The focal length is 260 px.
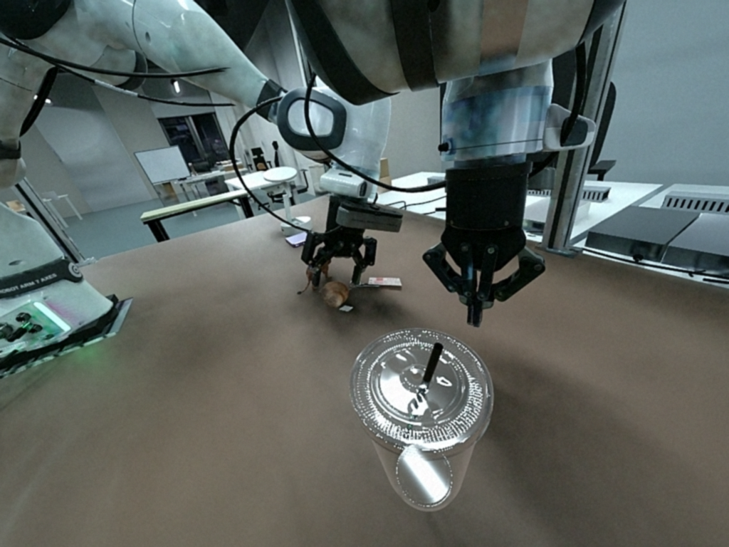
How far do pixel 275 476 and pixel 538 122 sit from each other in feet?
1.36

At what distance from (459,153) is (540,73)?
72 mm

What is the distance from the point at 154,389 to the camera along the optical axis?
15.87 inches

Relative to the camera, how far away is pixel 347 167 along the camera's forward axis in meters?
0.30

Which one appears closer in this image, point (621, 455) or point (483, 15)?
point (483, 15)

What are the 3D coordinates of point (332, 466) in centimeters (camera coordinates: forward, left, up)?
(27.3, 3.4, -20.5)

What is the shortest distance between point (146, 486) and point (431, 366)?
0.35 meters

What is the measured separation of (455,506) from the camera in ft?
0.76

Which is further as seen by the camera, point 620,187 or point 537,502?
point 620,187

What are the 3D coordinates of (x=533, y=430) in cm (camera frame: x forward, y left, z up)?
(27.4, -18.1, -16.8)

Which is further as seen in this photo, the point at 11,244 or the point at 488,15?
the point at 11,244

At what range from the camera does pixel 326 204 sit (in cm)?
133.3

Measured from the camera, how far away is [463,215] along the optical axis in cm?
24.8

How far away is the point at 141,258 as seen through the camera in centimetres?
100.9

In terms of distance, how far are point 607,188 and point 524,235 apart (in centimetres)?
87.3

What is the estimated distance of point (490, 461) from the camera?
25.5cm

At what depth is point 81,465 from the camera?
1.031 feet

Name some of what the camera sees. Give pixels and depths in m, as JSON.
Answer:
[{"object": "clear lid", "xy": [415, 414], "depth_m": 0.161}, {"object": "white round stand", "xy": [281, 175], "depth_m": 0.900}, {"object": "keychain", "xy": [332, 293], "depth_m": 0.494}]
